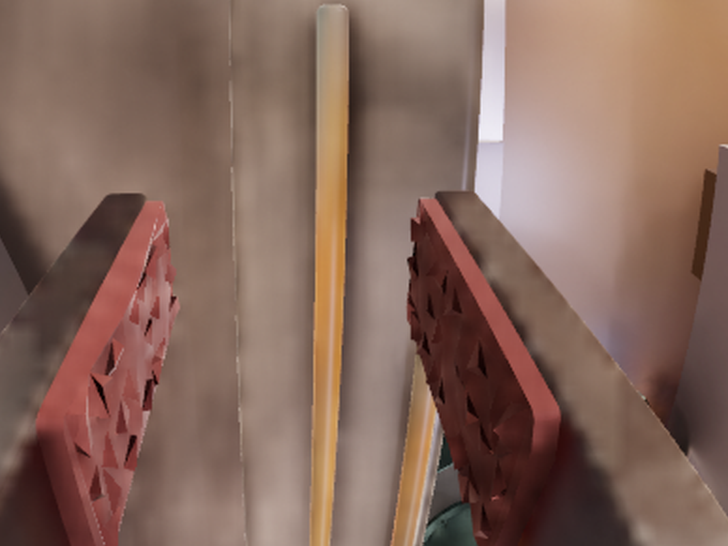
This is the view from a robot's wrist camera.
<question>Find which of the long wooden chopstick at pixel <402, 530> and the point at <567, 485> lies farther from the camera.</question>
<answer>the long wooden chopstick at pixel <402, 530></answer>
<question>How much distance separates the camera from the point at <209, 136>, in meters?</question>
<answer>0.222 meters</answer>
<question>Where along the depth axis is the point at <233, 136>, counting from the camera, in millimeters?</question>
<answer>161 millimeters</answer>
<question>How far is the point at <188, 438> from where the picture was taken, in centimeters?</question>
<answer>27.4 centimeters</answer>
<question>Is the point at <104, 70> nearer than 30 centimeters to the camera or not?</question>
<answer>yes</answer>
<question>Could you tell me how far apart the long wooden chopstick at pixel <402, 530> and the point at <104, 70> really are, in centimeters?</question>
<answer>20.1 centimeters</answer>
